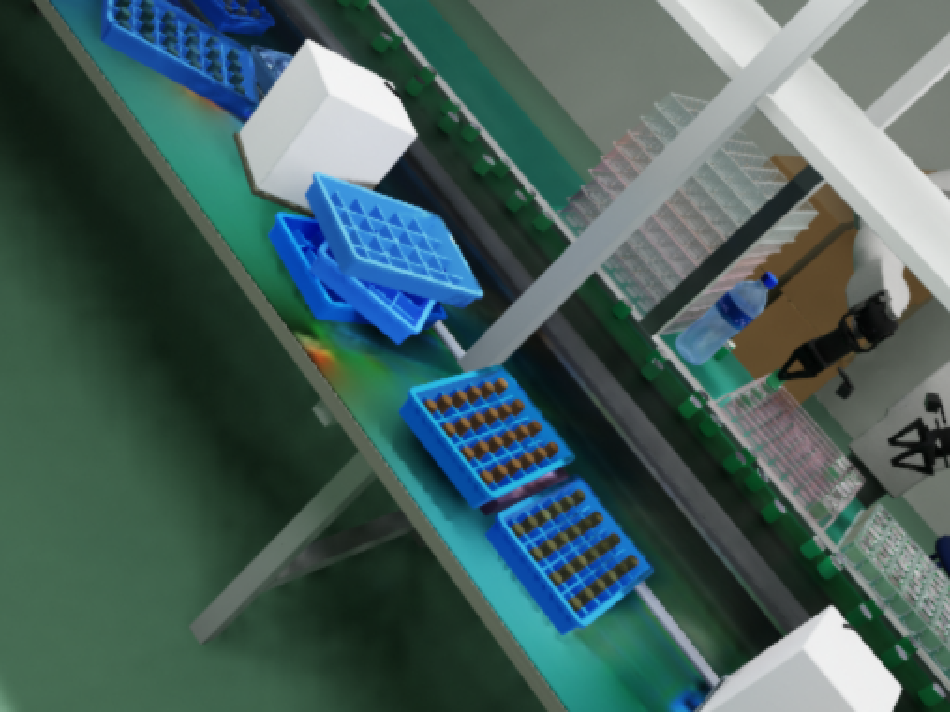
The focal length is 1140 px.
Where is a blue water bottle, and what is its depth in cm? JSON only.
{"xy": [746, 304], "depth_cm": 219.8}
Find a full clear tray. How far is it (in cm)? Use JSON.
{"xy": [911, 617], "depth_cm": 207.8}
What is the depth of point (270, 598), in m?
2.197
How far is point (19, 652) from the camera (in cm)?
176.8
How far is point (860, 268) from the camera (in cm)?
235.3
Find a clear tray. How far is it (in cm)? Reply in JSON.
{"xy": [812, 450], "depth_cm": 232.6}
